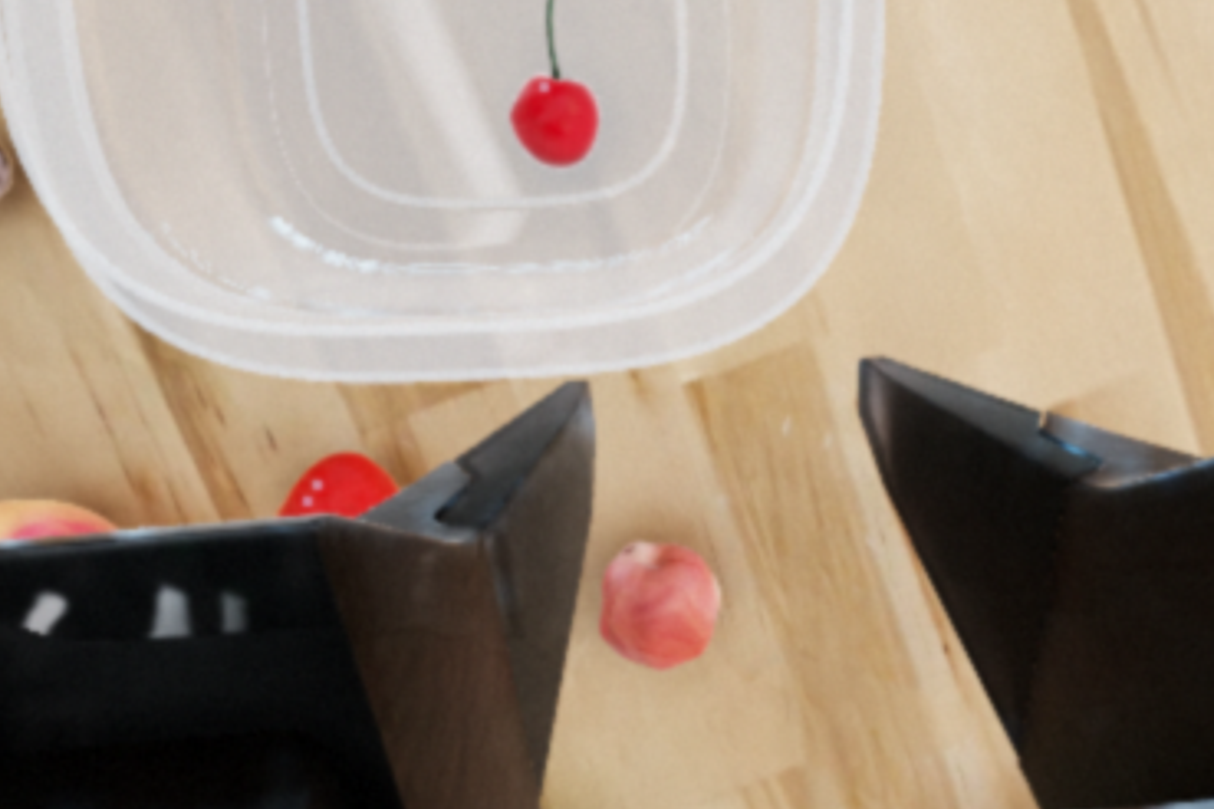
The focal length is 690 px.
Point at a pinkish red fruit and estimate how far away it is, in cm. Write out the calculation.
Location: (679, 596)
Edges: (602, 600), (716, 611)
Size in pixels = √((716 − 602)² + (611 − 600)²) = 115 px
Actual size ≈ 2.9 cm
Depth = focal length × actual size / size in pixels = 690 × 2.9 / 115 = 17.4 cm
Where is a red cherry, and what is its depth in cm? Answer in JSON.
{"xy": [567, 133], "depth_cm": 16.5}
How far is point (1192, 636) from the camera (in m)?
0.05
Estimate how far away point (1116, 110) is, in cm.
19.4
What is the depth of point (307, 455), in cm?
19.3
